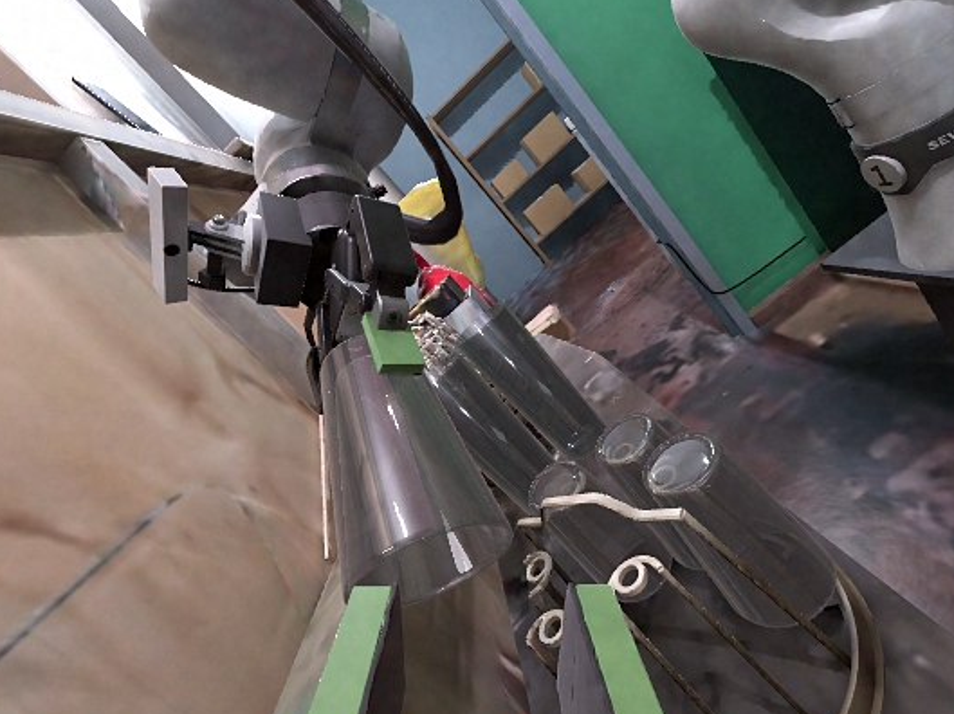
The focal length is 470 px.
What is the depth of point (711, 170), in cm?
135.1
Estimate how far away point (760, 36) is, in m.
0.426
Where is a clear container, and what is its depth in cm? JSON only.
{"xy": [579, 430], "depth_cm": 64.8}
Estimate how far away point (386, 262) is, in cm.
24.0
